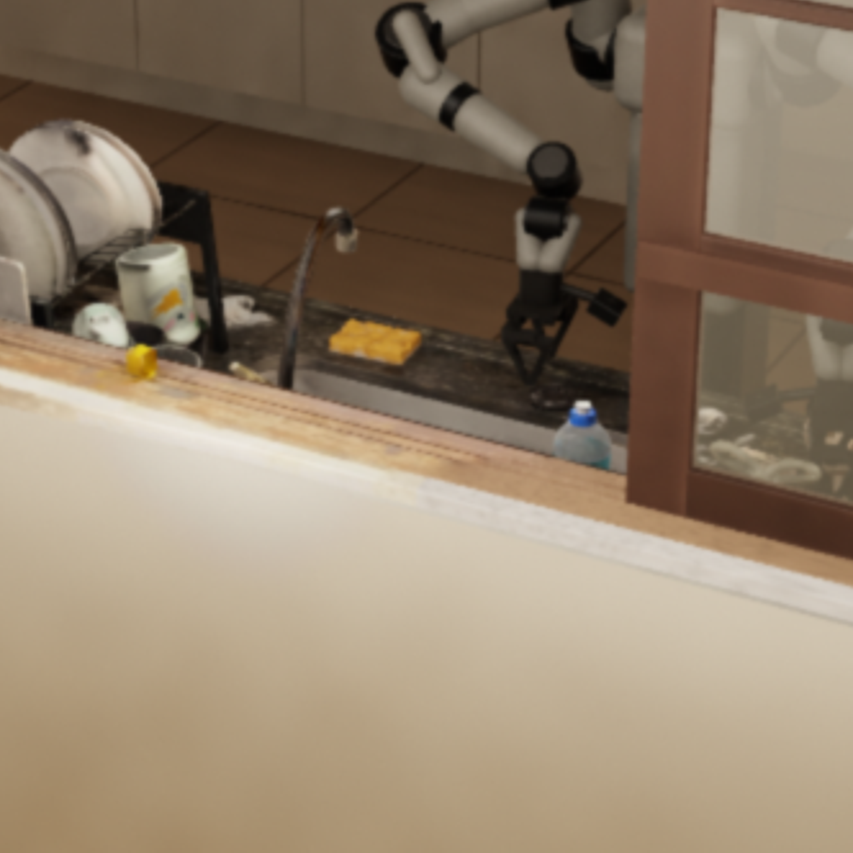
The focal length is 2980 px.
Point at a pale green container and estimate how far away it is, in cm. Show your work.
Position in the image: (142, 286)
Edge pixels: (123, 302), (192, 290)
Size in the image = √((192 - 123)² + (302 - 290)²) = 70 px
Actual size ≈ 8.8 cm
Distance from the camera = focal length · actual size / size in the image = 2980 · 8.8 / 70 = 374.6 cm
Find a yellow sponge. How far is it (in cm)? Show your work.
Position in the image: (358, 340)
Edge pixels: (335, 334), (413, 349)
Size in the image = √((413 - 335)² + (349 - 334)²) = 79 px
Actual size ≈ 11.0 cm
Distance from the camera = focal length · actual size / size in the image = 2980 · 11.0 / 79 = 414.9 cm
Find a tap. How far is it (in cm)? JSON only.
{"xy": [345, 214], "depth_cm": 347.3}
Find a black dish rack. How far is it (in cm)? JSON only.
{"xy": [183, 211], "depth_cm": 391.7}
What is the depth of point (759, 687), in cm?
308.2
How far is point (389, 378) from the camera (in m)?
3.935
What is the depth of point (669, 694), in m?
3.139
